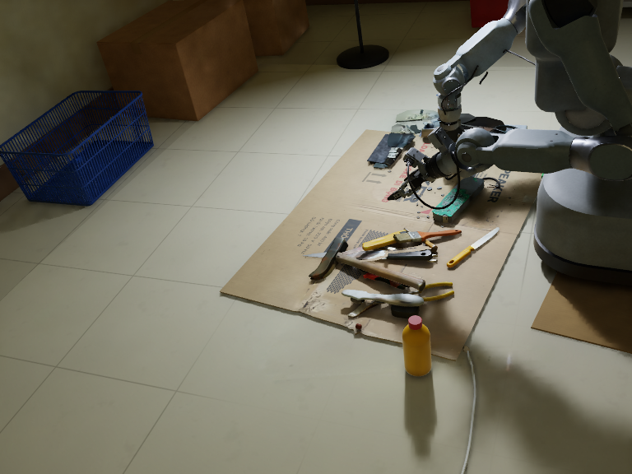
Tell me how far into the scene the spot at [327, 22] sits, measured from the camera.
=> ~3.75 m
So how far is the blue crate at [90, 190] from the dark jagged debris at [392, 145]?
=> ~1.19 m
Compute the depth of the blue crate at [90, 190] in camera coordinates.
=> ~2.58 m
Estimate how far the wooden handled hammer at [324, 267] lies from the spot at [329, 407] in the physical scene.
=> ~0.49 m
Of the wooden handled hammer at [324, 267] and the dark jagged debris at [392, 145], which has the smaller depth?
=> the wooden handled hammer
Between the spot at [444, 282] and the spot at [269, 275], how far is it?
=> ~0.52 m
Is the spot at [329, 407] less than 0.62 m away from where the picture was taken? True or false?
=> false
